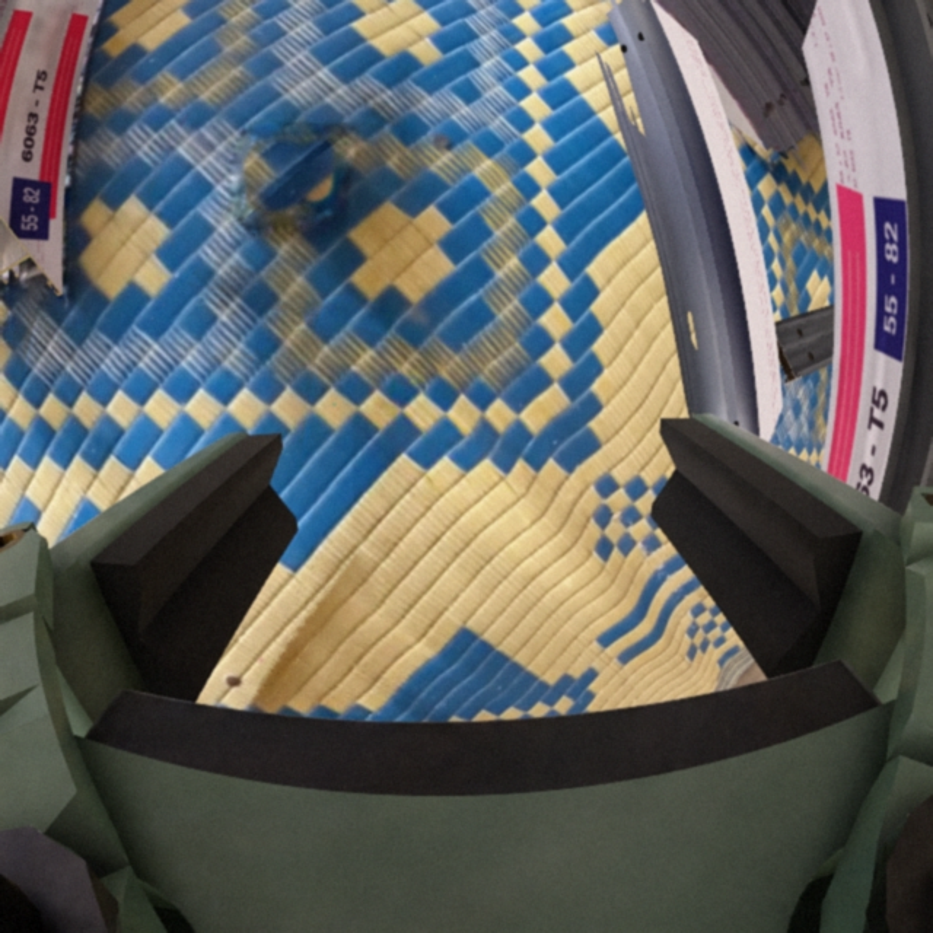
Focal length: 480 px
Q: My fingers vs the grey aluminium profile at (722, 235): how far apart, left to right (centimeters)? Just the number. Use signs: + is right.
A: 17.5
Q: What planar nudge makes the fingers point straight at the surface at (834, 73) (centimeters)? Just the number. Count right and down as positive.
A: [10.5, -11.4]
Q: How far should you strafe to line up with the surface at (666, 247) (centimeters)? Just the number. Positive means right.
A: 14.8
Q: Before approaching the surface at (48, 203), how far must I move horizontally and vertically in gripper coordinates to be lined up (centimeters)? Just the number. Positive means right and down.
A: [-22.8, -11.2]
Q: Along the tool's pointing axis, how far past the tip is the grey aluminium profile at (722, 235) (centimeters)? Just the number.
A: 20.8
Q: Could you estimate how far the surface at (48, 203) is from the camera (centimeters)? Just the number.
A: 16.0
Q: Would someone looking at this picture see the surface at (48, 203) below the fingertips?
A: no
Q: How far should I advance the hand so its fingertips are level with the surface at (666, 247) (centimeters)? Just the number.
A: 24.4
